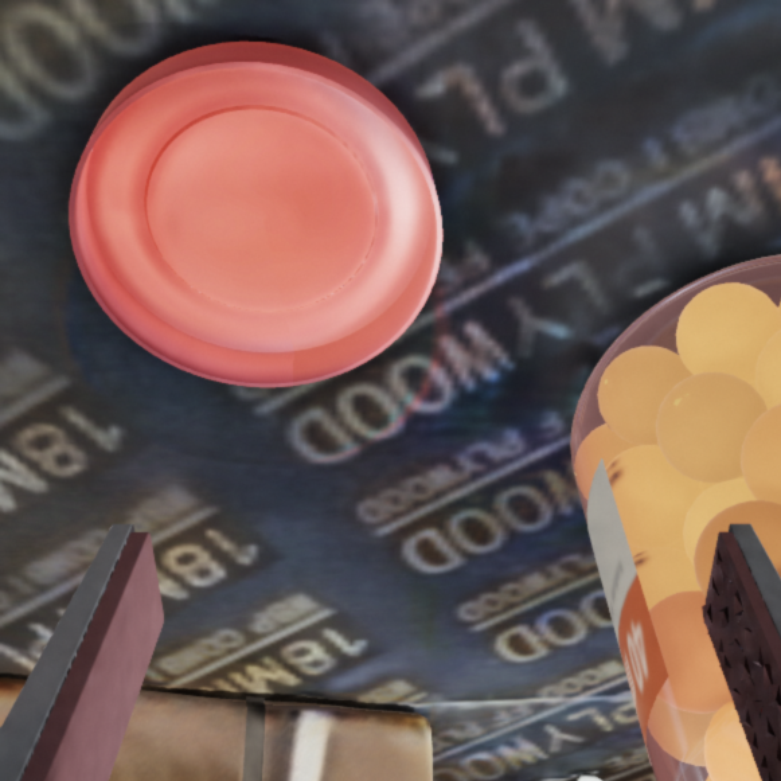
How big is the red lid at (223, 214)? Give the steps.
Physical size ≈ 12.9 cm
Edges: (68, 214), (440, 214)
Size in pixels = 440 − 68 = 372 px
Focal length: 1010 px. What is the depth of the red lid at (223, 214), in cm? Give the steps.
Distance from the camera = focal length × physical size ÷ size in pixels = 1010 × 12.9 ÷ 372 = 35.0 cm
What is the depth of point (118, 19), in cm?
31.7
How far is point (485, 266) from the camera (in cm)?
38.8
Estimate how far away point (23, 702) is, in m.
0.13
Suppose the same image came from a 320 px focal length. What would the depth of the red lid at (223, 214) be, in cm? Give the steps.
Distance from the camera = focal length × physical size ÷ size in pixels = 320 × 12.9 ÷ 372 = 11.1 cm
